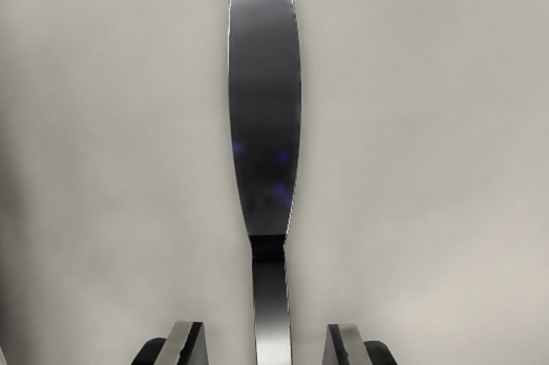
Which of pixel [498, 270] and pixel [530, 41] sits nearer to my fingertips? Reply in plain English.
Pixel [498, 270], it's closer.
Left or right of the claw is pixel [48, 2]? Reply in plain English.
Should be left.
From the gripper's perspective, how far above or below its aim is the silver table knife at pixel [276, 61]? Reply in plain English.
Estimate: 7.4 cm up.
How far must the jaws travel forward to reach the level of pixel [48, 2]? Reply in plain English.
That'd be 0.9 cm.
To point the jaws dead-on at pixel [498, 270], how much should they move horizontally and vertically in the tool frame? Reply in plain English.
Move 7.6 cm right and 1.3 cm up.
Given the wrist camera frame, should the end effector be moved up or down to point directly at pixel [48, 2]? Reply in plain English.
I'd say up.
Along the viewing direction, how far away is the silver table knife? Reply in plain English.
Depth: 7.0 cm.
